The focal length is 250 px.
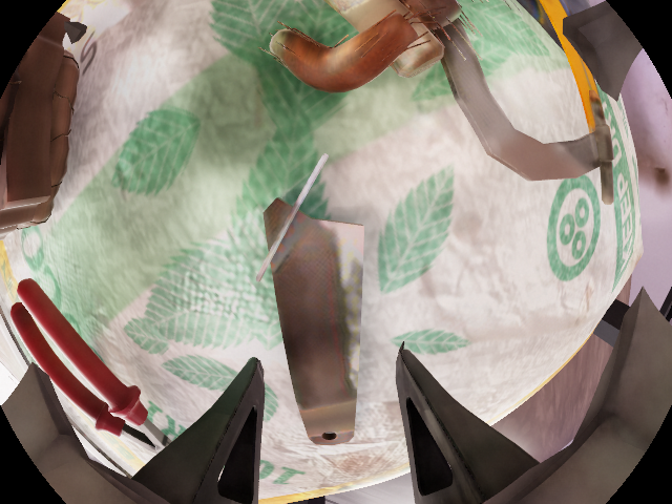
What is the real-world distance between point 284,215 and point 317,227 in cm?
1.3

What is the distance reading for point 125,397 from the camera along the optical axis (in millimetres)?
100

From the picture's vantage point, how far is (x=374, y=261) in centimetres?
10.3

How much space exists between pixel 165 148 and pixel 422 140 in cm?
10.9

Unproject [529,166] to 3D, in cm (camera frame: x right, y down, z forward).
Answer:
(8.8, -3.9, 8.7)

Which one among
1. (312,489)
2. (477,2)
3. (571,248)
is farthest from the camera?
(312,489)

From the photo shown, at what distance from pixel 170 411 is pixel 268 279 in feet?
0.417

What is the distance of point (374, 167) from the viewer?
9.3cm

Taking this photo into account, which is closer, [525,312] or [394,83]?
[394,83]

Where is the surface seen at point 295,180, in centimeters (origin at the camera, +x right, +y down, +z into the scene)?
(-1.5, -2.7, 9.3)

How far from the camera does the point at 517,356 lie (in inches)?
4.57

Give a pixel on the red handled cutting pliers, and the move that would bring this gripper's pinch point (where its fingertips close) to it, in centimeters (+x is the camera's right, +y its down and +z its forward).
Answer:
(89,368), offset (-14.2, 2.2, -1.1)

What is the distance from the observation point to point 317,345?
0.104m

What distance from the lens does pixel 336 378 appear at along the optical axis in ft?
0.357

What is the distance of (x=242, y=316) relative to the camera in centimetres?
10.7

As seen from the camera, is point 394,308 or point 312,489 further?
point 312,489

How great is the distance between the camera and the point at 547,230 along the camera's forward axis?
0.102 metres

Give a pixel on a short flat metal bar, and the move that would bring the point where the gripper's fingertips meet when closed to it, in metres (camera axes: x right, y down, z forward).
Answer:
(313, 280), offset (-0.006, -0.035, -0.001)

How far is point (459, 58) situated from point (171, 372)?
0.706 ft
